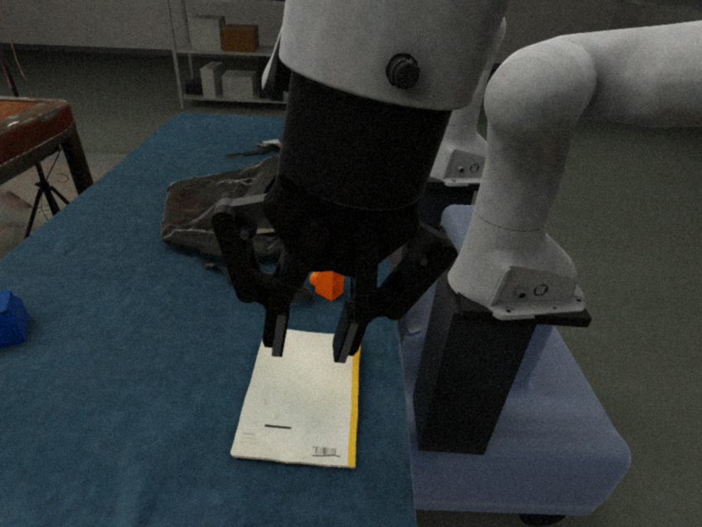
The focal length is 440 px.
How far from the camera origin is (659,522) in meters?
1.261

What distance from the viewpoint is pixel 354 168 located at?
18.3 centimetres

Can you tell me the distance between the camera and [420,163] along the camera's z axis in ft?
0.632

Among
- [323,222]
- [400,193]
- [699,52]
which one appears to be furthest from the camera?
[699,52]

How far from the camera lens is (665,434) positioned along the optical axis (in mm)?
1504

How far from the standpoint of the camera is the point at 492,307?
28.12 inches

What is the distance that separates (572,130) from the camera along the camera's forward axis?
0.555 metres

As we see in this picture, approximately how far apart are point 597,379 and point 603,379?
0.025 meters

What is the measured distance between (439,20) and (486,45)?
0.030 meters

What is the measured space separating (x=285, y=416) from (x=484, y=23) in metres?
0.481

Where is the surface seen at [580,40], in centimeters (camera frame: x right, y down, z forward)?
(28.9, -28.0, 56.5)

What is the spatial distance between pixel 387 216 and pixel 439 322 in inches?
24.92

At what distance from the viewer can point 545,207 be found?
2.110ft

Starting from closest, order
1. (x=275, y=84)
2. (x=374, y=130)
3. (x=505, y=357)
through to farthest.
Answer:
(x=374, y=130) → (x=275, y=84) → (x=505, y=357)

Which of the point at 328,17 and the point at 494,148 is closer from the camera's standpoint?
the point at 328,17

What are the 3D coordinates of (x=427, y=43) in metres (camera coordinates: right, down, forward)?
(0.026, -0.076, 0.153)

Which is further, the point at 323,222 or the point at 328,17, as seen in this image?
the point at 323,222

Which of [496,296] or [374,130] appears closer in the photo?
[374,130]

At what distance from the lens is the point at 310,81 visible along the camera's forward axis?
0.577 feet

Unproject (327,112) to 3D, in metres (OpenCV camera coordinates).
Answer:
(-0.009, -0.060, 0.175)

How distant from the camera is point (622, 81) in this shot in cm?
54.3

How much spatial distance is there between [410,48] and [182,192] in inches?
35.64

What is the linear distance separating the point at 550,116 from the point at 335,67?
1.395 feet
